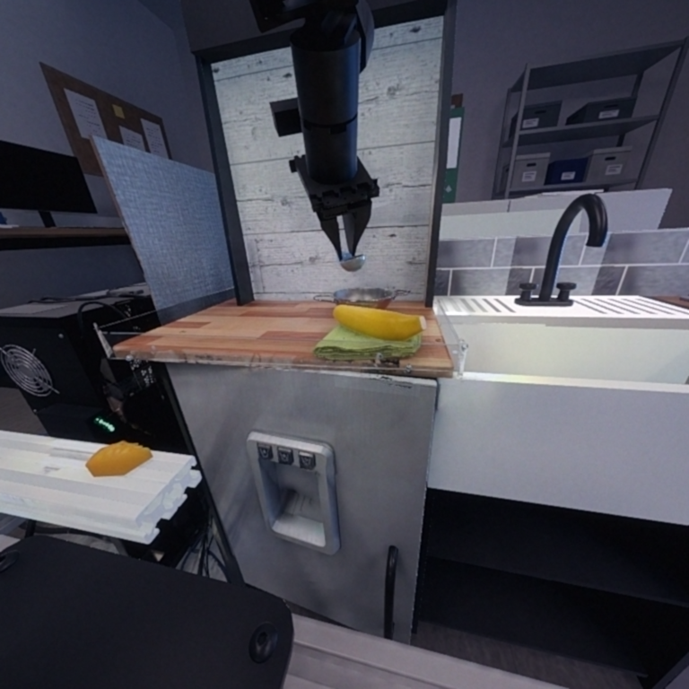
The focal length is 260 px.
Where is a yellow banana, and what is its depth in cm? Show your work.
Position in the image: (386, 327)
Edge pixels: (377, 339), (381, 310)
Size in the image = sqrt((381 - 377)^2 + (339 - 310)^2) = 29 px
Real size ≈ 2.9 cm
Depth = focal length * real size / size in the image = 260 * 2.9 / 29 = 26.0 cm
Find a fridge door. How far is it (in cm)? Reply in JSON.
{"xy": [318, 454], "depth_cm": 28.0}
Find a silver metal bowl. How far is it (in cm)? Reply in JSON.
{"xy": [377, 295], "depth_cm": 42.2}
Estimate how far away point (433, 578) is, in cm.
49.4
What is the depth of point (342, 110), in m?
0.233
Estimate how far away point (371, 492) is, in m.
0.295
